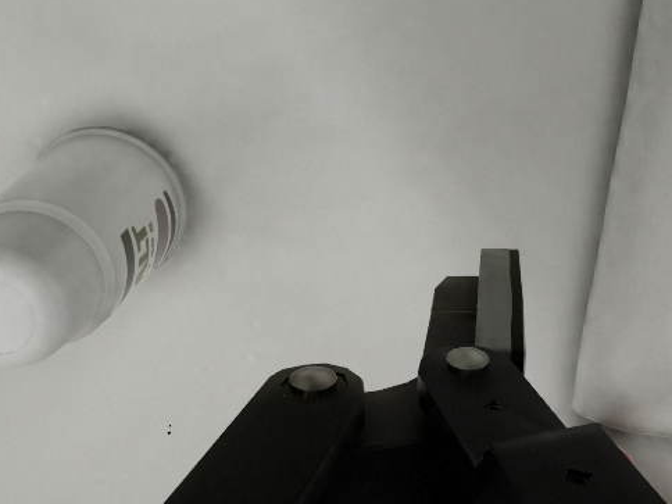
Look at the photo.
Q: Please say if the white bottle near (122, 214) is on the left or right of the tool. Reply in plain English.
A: Going by the photo, left.
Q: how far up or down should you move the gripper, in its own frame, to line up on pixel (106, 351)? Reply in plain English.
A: You'd move 66 mm down.
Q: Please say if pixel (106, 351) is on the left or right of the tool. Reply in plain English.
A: Going by the photo, left.
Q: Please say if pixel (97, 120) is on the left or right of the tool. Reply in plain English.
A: Going by the photo, left.
